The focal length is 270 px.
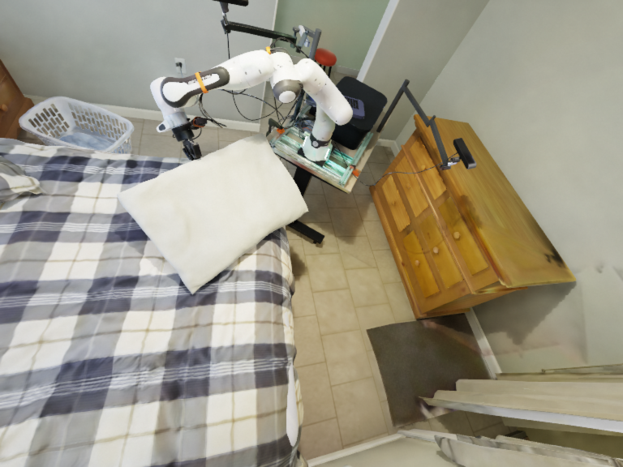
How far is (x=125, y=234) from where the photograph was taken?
1124 millimetres

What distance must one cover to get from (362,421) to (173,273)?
142.4 centimetres

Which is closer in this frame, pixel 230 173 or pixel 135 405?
pixel 135 405

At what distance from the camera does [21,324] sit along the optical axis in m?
0.871

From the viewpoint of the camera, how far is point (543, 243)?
1626 mm

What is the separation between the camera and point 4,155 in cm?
115.7

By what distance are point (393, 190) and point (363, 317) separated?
3.617 ft

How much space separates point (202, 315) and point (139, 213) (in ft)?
1.478

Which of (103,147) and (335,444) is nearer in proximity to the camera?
(335,444)

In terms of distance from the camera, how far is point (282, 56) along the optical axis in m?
1.051

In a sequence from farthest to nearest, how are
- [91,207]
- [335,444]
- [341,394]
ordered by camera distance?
[341,394] > [335,444] > [91,207]

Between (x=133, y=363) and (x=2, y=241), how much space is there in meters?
0.702

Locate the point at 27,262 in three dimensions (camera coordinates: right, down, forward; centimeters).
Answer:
(-102.9, 10.4, 97.0)

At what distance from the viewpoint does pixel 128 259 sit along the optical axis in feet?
3.517

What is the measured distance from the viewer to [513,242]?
1553 mm

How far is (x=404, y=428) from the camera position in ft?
5.522

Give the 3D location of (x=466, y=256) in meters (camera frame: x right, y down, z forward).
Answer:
(0.955, 0.143, 1.657)
